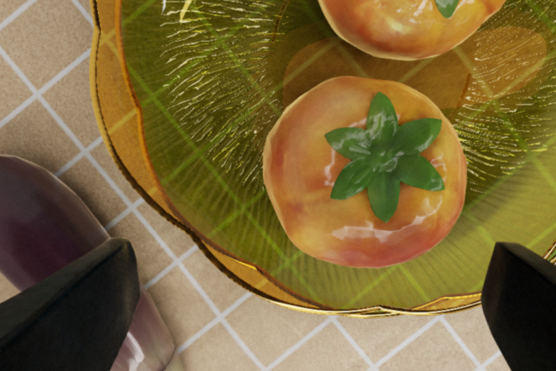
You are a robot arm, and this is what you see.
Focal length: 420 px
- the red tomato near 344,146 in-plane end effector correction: 0.010m right, then 0.024m up.
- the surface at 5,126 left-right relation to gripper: Left.
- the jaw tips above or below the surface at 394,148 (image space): Below.
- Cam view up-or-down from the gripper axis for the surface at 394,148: Up.
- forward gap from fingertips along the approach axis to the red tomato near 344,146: 0.040m.
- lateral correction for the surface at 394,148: Right.
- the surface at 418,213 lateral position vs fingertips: 0.037m right.
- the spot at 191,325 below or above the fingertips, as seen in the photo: Below.
